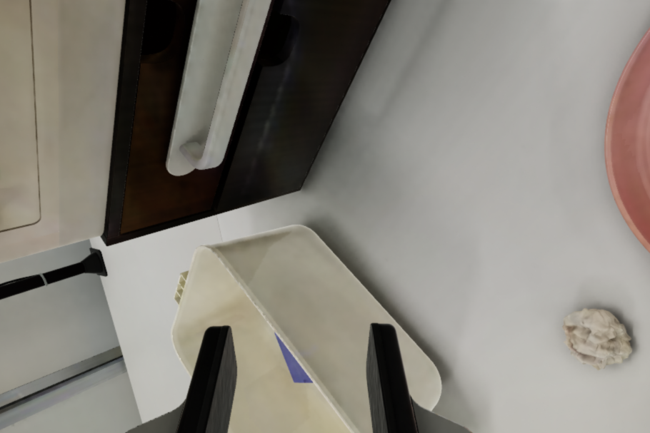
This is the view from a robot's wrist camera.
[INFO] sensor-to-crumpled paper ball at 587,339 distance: 0.28 meters
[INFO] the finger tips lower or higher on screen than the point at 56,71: Lower
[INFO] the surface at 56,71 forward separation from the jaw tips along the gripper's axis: 0.14 meters
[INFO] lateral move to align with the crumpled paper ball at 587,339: Right: 0.18 meters
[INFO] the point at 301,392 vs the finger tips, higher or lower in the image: Lower
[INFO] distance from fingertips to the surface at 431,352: 0.32 meters
